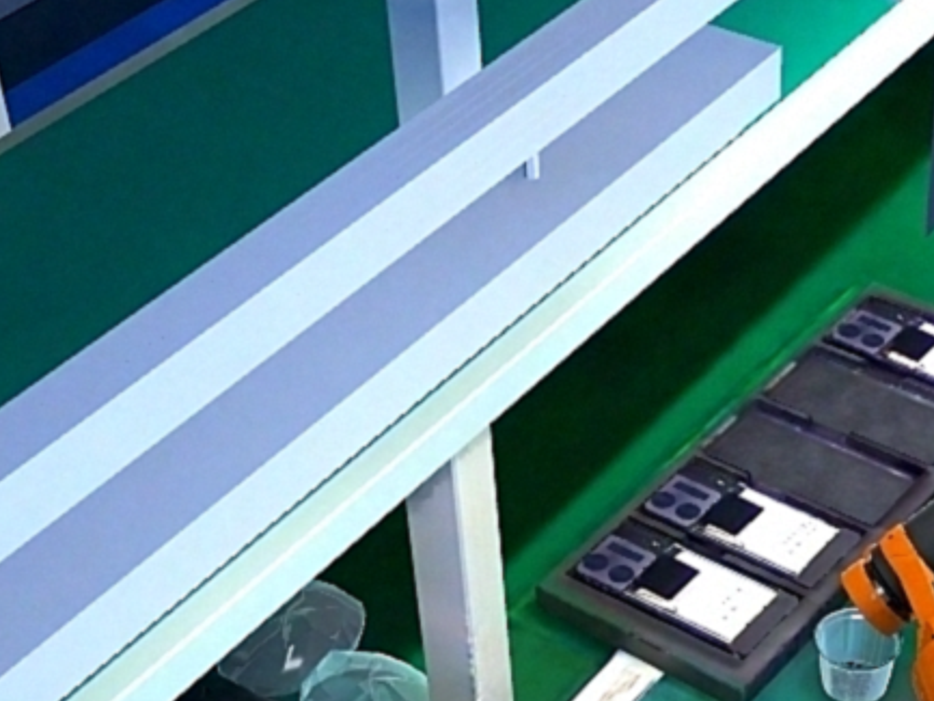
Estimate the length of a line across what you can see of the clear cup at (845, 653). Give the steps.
Real size ~ 6.1 cm
Edge pixels: (813, 641), (890, 671)
Apparent size = sqrt((890 - 813)**2 + (671 - 641)**2) = 83 px
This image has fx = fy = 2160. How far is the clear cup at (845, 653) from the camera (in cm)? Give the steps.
Depth = focal length * real size / apparent size = 2160 * 6.1 / 83 = 158.7 cm
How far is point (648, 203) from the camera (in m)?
0.887
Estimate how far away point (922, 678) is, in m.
1.241
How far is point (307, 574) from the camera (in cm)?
112.5
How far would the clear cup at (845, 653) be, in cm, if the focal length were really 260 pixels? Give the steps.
Depth = focal length * real size / apparent size = 260 * 6.1 / 83 = 19.1 cm
